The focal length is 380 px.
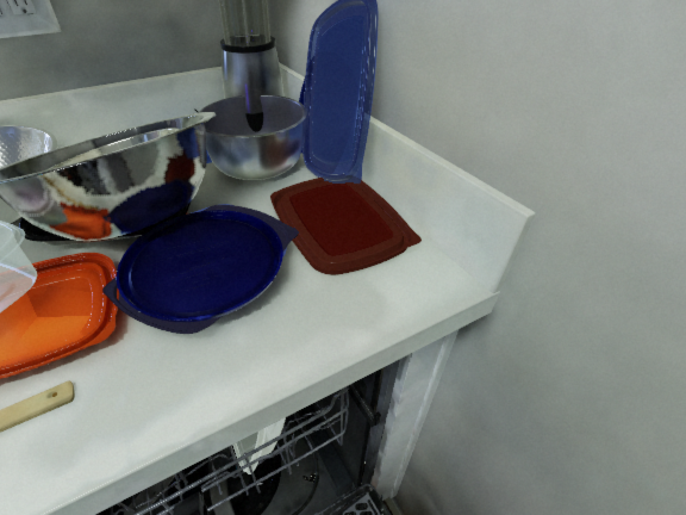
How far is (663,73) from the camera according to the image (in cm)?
26.9

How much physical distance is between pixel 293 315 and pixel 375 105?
12.72 inches

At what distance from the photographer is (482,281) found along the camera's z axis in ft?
1.507

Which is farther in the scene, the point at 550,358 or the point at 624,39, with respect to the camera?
the point at 550,358

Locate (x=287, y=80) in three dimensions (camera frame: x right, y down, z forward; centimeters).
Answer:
(-11.2, -34.7, 73.3)

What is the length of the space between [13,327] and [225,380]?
24.6 cm

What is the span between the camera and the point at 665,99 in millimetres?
273

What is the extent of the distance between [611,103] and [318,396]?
0.347m

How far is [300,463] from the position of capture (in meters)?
1.019

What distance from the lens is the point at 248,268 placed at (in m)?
0.425

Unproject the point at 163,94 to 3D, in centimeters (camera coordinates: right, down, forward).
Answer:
(-34.7, -31.3, 69.9)

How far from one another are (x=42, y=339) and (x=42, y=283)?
0.091 metres

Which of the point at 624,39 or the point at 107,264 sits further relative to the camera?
the point at 107,264

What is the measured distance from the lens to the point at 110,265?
0.440m

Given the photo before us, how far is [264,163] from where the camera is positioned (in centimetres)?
58.3

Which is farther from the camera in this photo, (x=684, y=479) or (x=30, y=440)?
(x=684, y=479)

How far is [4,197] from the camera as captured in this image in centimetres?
36.2
